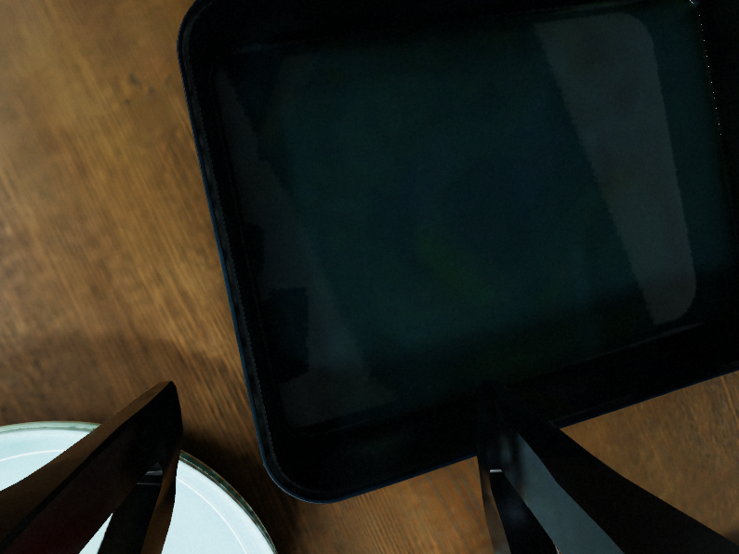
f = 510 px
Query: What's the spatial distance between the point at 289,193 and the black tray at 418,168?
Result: About 59 mm apart.
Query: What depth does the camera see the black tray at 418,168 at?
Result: Somewhere near 225 mm.
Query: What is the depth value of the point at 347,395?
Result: Its depth is about 222 mm.
